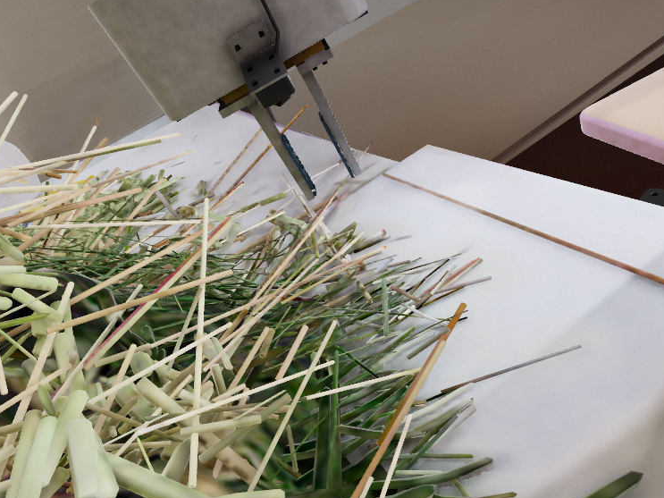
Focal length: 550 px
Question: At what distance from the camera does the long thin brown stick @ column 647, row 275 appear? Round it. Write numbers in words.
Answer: Twenty-six centimetres.

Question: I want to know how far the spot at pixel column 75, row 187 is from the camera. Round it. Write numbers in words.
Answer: Twenty centimetres.

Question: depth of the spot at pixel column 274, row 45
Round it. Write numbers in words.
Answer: Thirty-six centimetres.

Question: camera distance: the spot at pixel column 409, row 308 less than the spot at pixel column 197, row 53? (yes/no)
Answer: Yes.

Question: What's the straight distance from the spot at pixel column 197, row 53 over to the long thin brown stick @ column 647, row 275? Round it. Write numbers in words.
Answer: Twenty-nine centimetres.

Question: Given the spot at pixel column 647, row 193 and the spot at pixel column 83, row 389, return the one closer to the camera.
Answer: The spot at pixel column 83, row 389.

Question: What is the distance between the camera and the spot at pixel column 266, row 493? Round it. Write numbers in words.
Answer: Eighteen centimetres.

